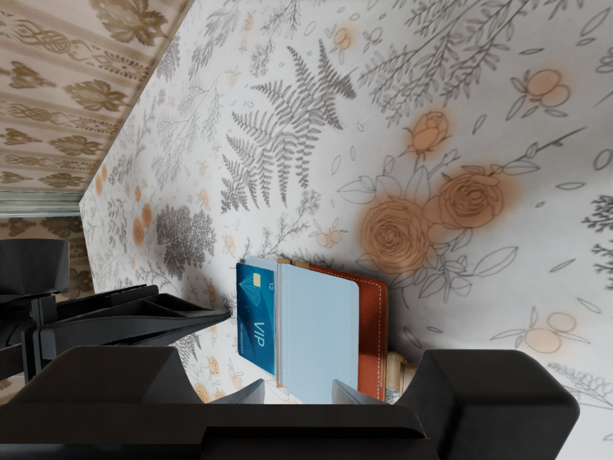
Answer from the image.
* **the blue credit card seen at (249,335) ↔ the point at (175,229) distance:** 15.9 centimetres
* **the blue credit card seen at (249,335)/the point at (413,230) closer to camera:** the point at (413,230)
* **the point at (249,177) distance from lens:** 22.2 centimetres
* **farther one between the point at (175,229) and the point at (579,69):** the point at (175,229)
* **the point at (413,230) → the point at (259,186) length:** 12.5 centimetres
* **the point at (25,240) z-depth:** 23.7 centimetres
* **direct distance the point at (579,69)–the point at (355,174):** 10.0 centimetres
